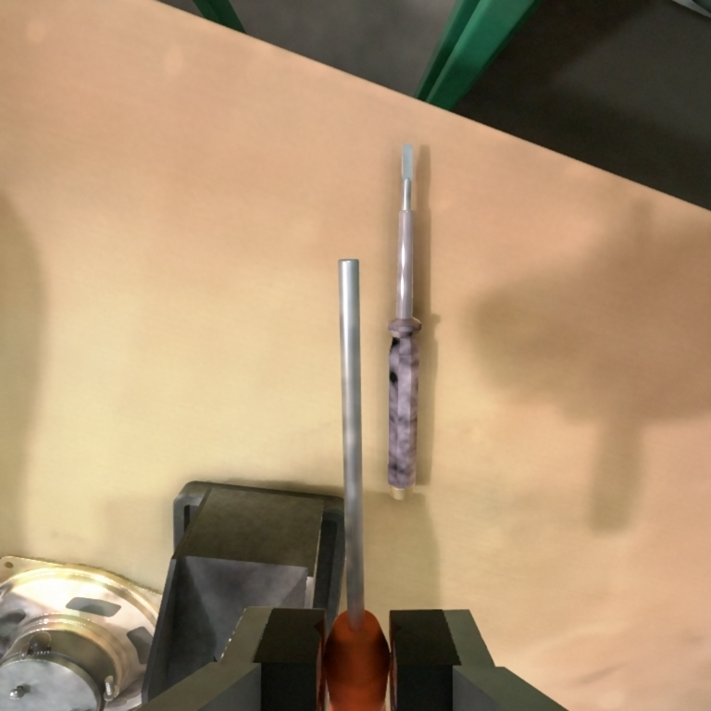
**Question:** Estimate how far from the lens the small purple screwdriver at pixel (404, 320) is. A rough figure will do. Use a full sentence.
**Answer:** The small purple screwdriver at pixel (404, 320) is at a depth of 0.15 meters.

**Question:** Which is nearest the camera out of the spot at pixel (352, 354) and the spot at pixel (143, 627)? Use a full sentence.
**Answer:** Looking at the spot at pixel (352, 354) and the spot at pixel (143, 627), the camera sits closer to the spot at pixel (352, 354).

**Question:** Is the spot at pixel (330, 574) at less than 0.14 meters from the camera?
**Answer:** no

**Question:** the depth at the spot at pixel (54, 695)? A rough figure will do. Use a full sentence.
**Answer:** The distance between the lens and the spot at pixel (54, 695) is 0.18 meters.

